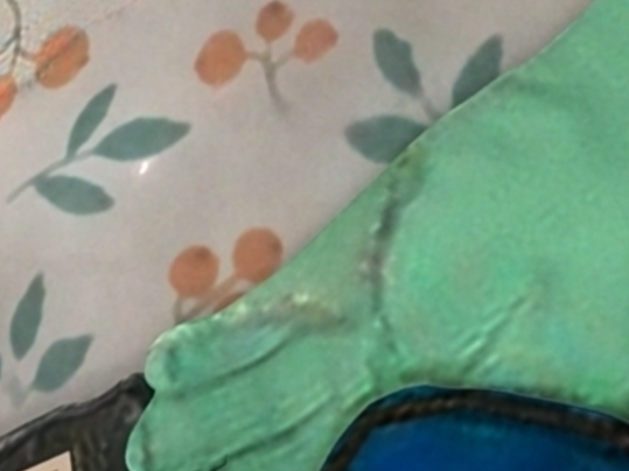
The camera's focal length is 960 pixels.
Find the distance between point x=51, y=13 and the camera. Report lengths in centimeters. Answer in a sentence. Answer: The distance from the camera to point x=51, y=13 is 40.5 cm.
How much is the distance from point x=27, y=218 to point x=508, y=203? Report lengths in centimeters. Answer in a sentence. Answer: The distance from point x=27, y=218 to point x=508, y=203 is 18.7 cm.
From the camera, how far is point x=329, y=209? Report lengths in centimeters. Answer in a sentence. Answer: The distance from the camera to point x=329, y=209 is 30.1 cm.
Point x=553, y=120 from point x=628, y=61, distance? Report lengths in centimeters. Answer in a sentence. Answer: Measured point to point, point x=553, y=120 and point x=628, y=61 are 2.7 cm apart.
does the camera sit more than 62 cm from point x=481, y=310 Answer: No.
